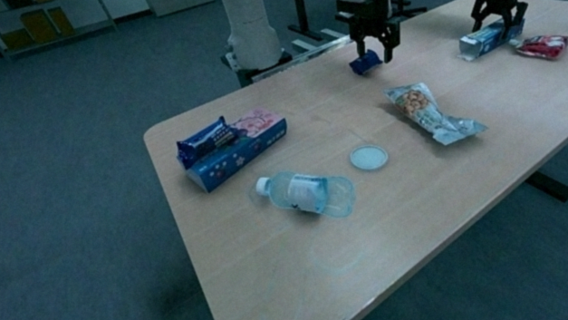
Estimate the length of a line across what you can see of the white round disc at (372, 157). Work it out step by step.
True size ≈ 7.4 cm
Opposite edges: (349, 157), (388, 157)
Apparent size = 388 - 349 = 39 px
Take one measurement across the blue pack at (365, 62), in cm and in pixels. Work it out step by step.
True size ≈ 8.3 cm
Opposite edges: (354, 72), (377, 54)
Apparent size = √((377 - 354)² + (72 - 54)²) = 29 px
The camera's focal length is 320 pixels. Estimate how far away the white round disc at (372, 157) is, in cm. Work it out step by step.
Depth = focal length · true size / apparent size = 320 · 7.4 / 39 = 60.7 cm
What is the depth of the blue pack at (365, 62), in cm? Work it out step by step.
Depth = focal length · true size / apparent size = 320 · 8.3 / 29 = 91.6 cm
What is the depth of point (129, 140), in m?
2.108
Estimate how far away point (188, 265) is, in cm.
130.3
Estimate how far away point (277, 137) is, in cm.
69.6
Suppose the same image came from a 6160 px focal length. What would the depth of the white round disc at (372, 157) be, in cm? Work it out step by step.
Depth = focal length · true size / apparent size = 6160 · 7.4 / 39 = 1168.8 cm
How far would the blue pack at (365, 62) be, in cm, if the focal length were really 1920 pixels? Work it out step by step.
Depth = focal length · true size / apparent size = 1920 · 8.3 / 29 = 549.5 cm
